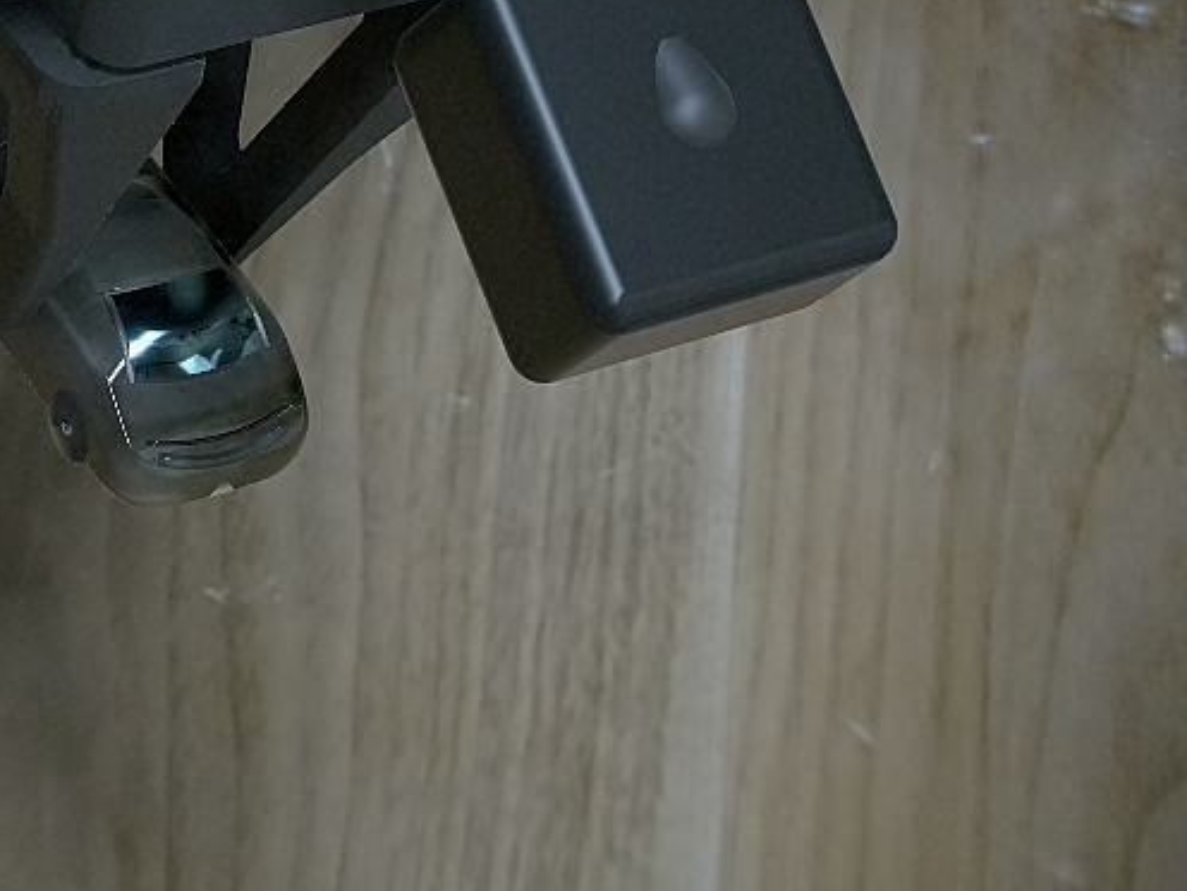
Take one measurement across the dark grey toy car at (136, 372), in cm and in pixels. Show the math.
Real size ≈ 3.3 cm
Endpoints: (53, 435), (253, 285)
Size in pixels = √((253 − 53)² + (435 − 285)²) = 250 px
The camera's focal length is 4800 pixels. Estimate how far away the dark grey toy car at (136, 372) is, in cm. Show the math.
Distance = focal length × real size / size in pixels = 4800 × 3.3 / 250 = 63.4 cm
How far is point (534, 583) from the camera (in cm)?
73.1
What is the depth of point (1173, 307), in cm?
81.5
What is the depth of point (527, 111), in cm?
50.2
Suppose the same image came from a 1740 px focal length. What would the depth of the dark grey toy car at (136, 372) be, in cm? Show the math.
Distance = focal length × real size / size in pixels = 1740 × 3.3 / 250 = 23.0 cm
